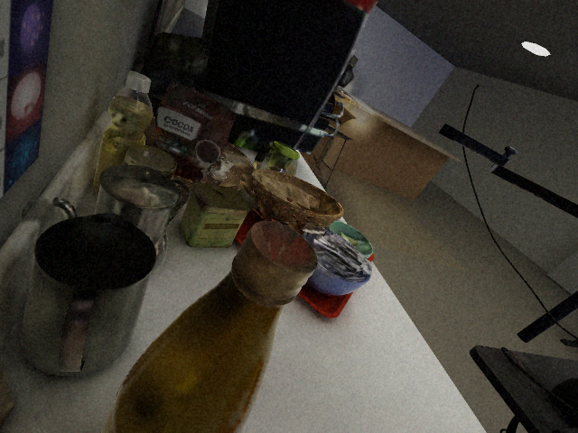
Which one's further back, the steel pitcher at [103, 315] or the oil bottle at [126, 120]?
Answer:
oil bottle
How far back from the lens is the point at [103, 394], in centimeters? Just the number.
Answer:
27.3
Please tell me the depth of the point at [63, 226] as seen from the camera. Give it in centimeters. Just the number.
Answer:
25.9
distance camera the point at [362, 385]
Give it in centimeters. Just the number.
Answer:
43.7
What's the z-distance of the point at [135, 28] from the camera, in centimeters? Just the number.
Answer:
61.0
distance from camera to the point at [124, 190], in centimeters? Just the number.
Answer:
32.3
